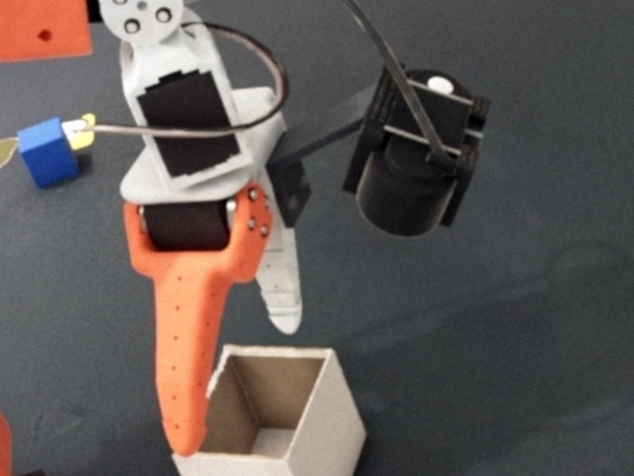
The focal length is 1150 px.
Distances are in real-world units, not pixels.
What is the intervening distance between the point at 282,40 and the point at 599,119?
0.896 ft

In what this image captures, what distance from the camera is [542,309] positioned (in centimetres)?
51.6

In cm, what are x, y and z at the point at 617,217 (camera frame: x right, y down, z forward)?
(14.5, -1.0, 55.5)

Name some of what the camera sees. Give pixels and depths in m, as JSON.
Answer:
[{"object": "blue cube", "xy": [36, 151], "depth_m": 0.725}]

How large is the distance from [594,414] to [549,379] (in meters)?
0.028

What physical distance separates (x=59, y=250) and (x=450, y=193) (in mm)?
364

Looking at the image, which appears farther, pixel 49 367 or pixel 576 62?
pixel 576 62

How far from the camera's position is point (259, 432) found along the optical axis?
1.640 feet

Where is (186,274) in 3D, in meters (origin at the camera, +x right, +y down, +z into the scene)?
(-0.044, 0.012, 0.387)

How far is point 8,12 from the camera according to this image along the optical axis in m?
0.340

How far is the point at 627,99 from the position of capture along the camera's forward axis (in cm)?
63.6

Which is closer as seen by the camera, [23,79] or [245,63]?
[245,63]

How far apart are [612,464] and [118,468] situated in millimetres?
213

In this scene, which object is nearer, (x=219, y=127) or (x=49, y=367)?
(x=219, y=127)

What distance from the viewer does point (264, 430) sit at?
50.0 centimetres

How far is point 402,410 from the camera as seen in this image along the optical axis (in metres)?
0.489

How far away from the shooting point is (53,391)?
56.5cm

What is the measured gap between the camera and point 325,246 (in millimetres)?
601
